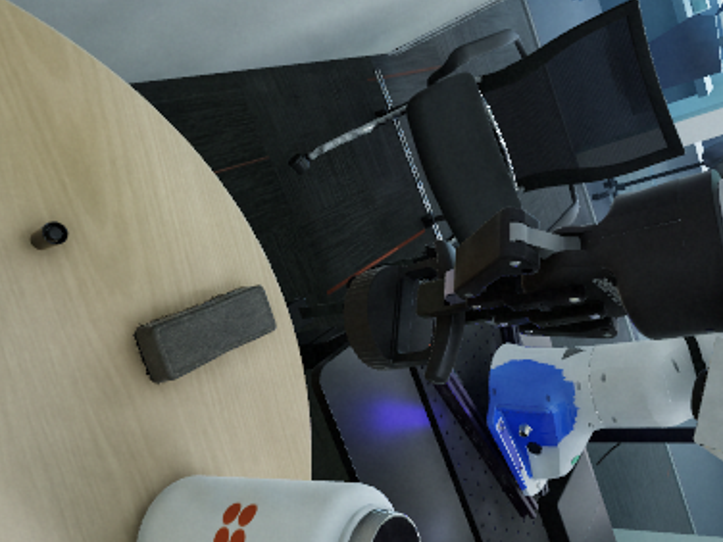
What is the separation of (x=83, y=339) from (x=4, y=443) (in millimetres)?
88

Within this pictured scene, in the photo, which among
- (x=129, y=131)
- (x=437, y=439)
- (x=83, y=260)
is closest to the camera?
(x=83, y=260)

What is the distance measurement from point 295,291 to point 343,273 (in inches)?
8.20

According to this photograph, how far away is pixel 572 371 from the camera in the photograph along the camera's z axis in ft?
2.41

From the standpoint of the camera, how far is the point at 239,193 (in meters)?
1.50

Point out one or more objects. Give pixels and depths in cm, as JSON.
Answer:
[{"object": "black lid", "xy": [391, 341], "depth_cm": 35.9}, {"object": "dark grey whiteboard eraser", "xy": [245, 321], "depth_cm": 55.5}]

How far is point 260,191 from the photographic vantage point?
155.4cm

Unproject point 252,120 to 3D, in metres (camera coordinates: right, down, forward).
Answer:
(-0.295, -0.417, 1.578)

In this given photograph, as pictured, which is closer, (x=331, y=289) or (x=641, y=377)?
(x=641, y=377)

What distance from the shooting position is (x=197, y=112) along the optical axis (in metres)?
1.45

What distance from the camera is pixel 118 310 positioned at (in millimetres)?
497

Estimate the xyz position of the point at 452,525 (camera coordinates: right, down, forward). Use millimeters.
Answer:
(127, 347, 771)

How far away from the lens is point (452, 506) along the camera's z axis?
779mm

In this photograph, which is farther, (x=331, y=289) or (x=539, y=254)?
(x=331, y=289)

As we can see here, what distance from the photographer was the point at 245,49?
1.34m

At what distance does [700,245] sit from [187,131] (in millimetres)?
1359

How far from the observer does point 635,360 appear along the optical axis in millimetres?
686

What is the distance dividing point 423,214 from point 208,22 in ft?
4.05
